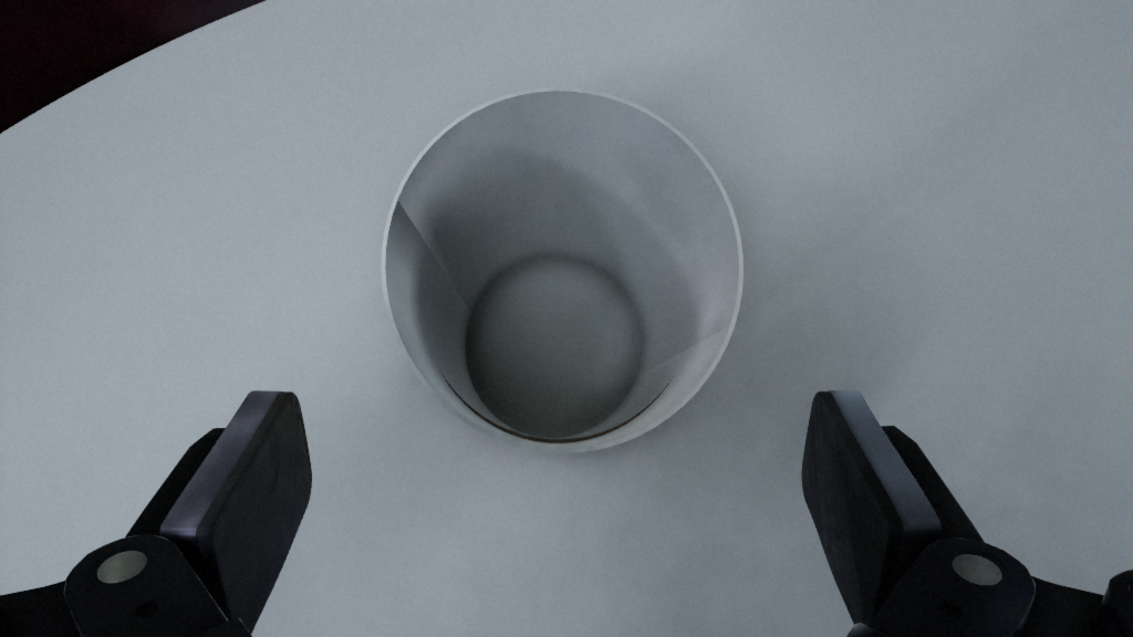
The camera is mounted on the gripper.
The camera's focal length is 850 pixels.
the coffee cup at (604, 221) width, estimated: 8 cm
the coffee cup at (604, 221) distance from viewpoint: 23 cm
